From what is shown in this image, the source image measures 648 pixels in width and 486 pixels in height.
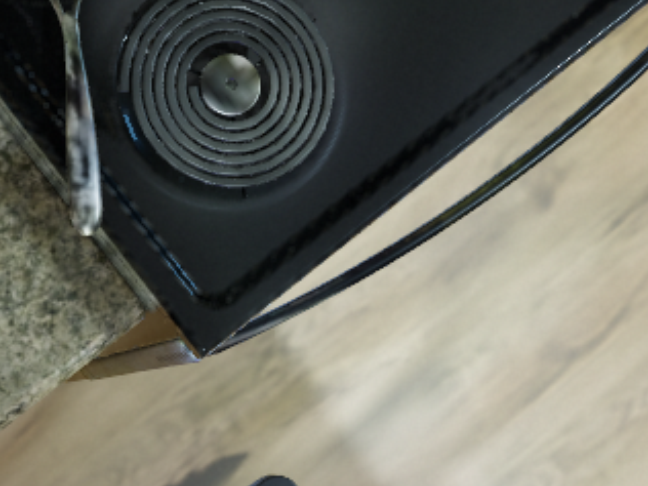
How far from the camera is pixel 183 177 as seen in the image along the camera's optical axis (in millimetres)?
1424

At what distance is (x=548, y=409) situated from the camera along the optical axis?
252.2 cm

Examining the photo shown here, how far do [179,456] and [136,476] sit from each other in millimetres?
65

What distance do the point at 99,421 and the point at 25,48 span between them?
3.402 ft

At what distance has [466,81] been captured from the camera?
1.490 m

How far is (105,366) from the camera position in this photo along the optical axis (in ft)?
6.183

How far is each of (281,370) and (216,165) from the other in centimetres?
104.2

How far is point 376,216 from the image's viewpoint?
4.757 ft

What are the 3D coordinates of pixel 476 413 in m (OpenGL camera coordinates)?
(0.211, -0.237, -2.493)

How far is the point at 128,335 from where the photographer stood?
162.3 centimetres

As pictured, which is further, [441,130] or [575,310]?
[575,310]

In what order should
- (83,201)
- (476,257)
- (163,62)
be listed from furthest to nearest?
1. (476,257)
2. (163,62)
3. (83,201)

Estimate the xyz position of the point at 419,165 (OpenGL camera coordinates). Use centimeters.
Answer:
(7.7, 6.3, -146.2)

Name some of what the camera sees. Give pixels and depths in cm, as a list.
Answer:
- curved bar [587, 109]: 159.4 cm

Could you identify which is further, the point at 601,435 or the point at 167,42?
the point at 601,435

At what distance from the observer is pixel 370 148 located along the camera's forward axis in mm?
1462

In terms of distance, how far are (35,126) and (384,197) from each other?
0.944 feet

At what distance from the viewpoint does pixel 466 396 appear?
249.2 centimetres
